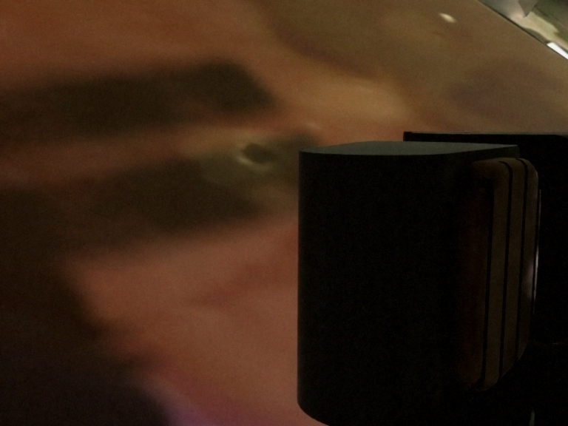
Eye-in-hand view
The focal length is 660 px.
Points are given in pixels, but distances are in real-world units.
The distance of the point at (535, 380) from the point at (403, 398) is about 1 inch.
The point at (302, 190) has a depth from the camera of 2 inches.
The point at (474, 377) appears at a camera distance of 2 inches.
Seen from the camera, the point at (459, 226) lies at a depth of 2 inches.
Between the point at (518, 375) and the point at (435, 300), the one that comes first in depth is the point at (435, 300).
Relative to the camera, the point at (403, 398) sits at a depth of 2 inches.
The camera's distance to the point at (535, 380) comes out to 3 inches.
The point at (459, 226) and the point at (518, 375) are 1 inch apart.
